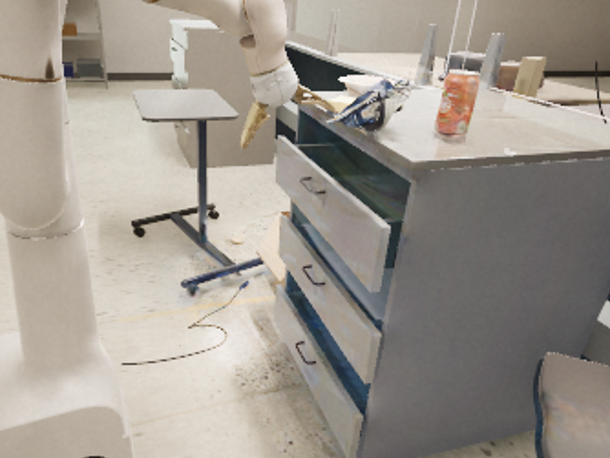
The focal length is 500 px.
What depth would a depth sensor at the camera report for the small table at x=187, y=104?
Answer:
Approximately 210.8 centimetres
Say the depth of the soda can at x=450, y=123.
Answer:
Approximately 103.8 centimetres
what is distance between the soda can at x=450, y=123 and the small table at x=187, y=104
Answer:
Approximately 136.0 centimetres
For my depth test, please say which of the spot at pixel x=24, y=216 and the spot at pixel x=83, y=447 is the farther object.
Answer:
The spot at pixel x=83, y=447
